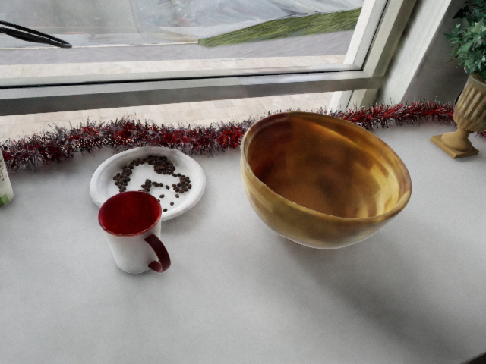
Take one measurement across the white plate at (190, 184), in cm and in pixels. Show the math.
Real size: about 22.3 cm
Opposite edges: (96, 169), (203, 192)
Size in pixels = sqrt((203 - 96)^2 + (192 - 169)^2) = 109 px
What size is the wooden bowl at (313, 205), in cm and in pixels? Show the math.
Real size: about 28.4 cm
Opposite edges: (242, 180), (411, 180)
Size in pixels = 411 - 242 = 169 px
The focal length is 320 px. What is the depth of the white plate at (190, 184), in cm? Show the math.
Distance = focal length * real size / size in pixels = 320 * 22.3 / 109 = 65.5 cm
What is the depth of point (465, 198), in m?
0.75
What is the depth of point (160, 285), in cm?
50.6
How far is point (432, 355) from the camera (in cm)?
47.6
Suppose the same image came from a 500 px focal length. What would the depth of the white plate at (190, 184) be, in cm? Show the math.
Distance = focal length * real size / size in pixels = 500 * 22.3 / 109 = 102.3 cm
